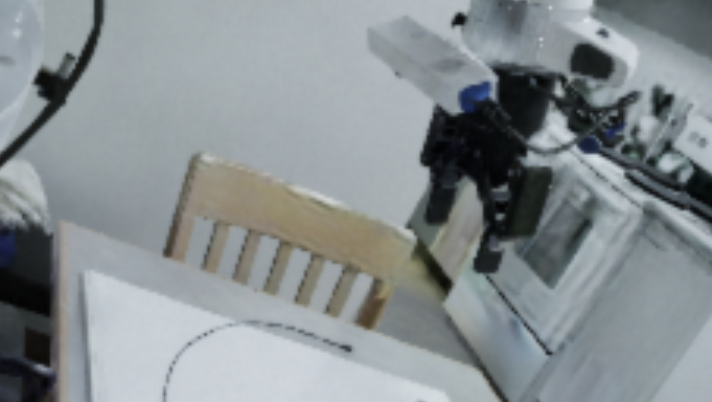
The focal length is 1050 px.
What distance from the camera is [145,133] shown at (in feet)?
7.817

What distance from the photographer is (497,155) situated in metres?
0.835

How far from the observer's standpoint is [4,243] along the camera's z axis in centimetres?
202.2

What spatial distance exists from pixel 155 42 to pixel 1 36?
160.6 cm

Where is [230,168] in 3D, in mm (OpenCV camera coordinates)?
(-205, -53, 1698)

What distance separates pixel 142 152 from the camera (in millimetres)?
2398

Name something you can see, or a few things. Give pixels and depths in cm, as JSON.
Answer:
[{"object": "chair", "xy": [277, 218], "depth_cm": 175.6}]

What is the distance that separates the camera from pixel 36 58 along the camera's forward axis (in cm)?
76.8

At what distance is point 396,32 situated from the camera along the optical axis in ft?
2.684

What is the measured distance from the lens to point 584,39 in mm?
781

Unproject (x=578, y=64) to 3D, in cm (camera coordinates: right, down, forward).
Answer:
(16.1, -9.9, 78.8)

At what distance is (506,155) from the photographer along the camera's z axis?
82.6 centimetres
